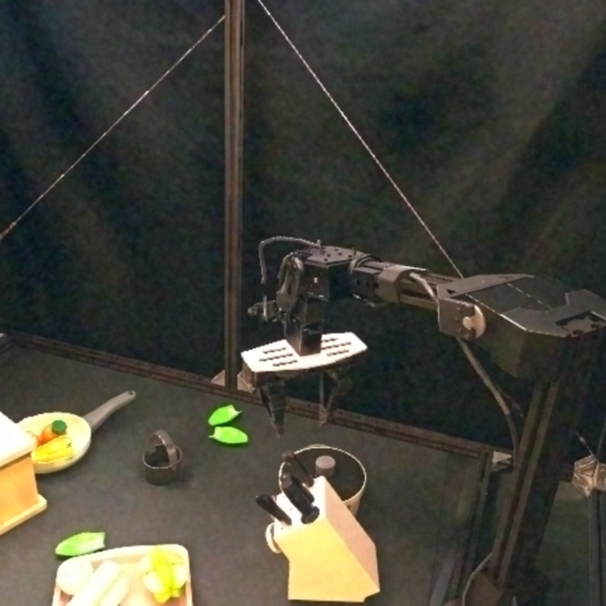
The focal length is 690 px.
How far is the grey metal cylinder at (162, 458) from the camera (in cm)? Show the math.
Real size ≈ 7.9 cm
Endpoints: (162, 430), (162, 486)
Size in the image = 486 - 430 = 56 px
Distance = focal length * real size / size in the image = 690 * 7.9 / 56 = 97.3 cm
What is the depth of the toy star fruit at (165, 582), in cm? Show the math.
Real size ≈ 4.7 cm
Endpoints: (154, 594), (184, 564)
Size in the image = sqrt((184 - 154)^2 + (594 - 564)^2) = 42 px
Distance = focal length * real size / size in the image = 690 * 4.7 / 42 = 77.2 cm
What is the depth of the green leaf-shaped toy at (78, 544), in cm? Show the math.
Real size ≈ 5.2 cm
Endpoints: (60, 544), (104, 544)
Size in the image = 104 - 60 = 44 px
Distance = focal length * real size / size in the image = 690 * 5.2 / 44 = 81.5 cm
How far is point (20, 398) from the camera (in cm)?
112.1
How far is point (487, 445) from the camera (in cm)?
109.0
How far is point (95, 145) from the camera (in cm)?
106.5
